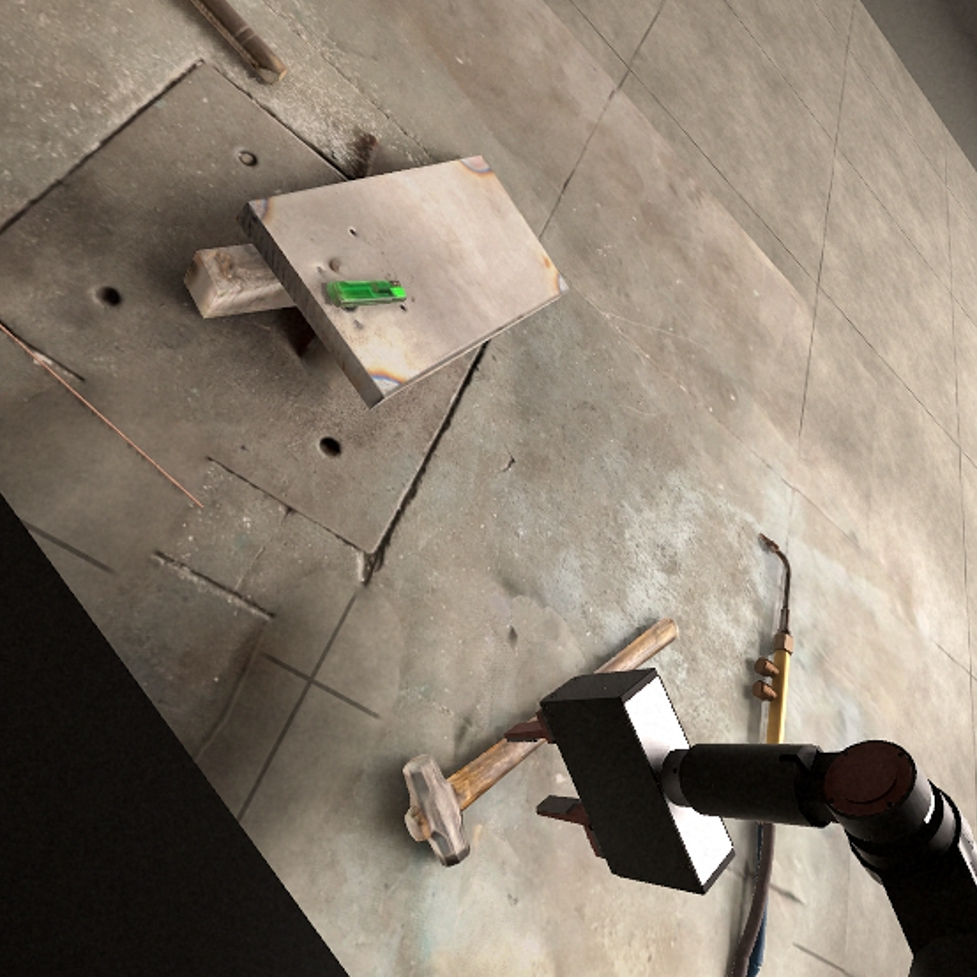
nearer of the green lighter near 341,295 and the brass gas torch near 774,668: The green lighter.
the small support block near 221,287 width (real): 76 mm.
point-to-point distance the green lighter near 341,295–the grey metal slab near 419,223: 177 mm.
